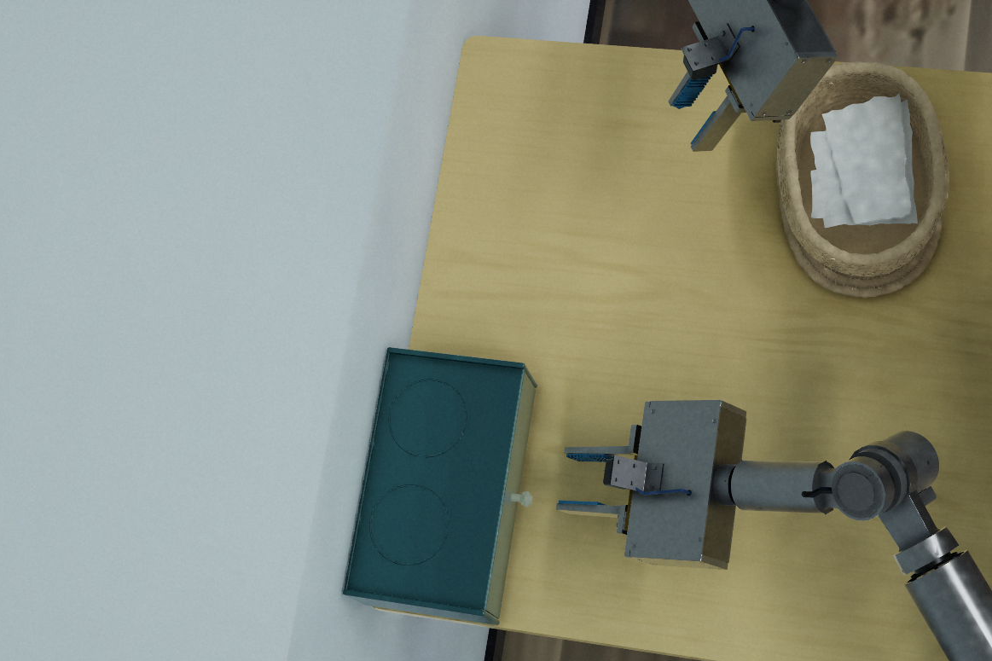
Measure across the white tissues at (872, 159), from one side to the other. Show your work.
True size: about 9.4 cm
Edges: (815, 163), (911, 158)
Size in pixels = sqrt((911 - 815)^2 + (163 - 158)^2) = 96 px
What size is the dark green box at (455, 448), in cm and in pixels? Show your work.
True size: about 25.1 cm
Edges: (425, 614), (472, 356)
Size in pixels = sqrt((472 - 425)^2 + (614 - 356)^2) = 262 px
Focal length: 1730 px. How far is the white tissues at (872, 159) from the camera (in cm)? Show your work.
Depth = focal length * true size / size in pixels = 1730 * 9.4 / 96 = 169.4 cm
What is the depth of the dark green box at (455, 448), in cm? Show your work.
Depth = focal length * true size / size in pixels = 1730 * 25.1 / 262 = 165.7 cm
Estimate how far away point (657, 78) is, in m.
1.80
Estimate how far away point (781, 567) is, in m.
1.65
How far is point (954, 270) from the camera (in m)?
1.69
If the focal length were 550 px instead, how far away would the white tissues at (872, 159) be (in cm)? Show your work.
Depth = focal length * true size / size in pixels = 550 * 9.4 / 96 = 53.9 cm
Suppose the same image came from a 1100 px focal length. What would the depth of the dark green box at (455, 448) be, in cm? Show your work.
Depth = focal length * true size / size in pixels = 1100 * 25.1 / 262 = 105.4 cm
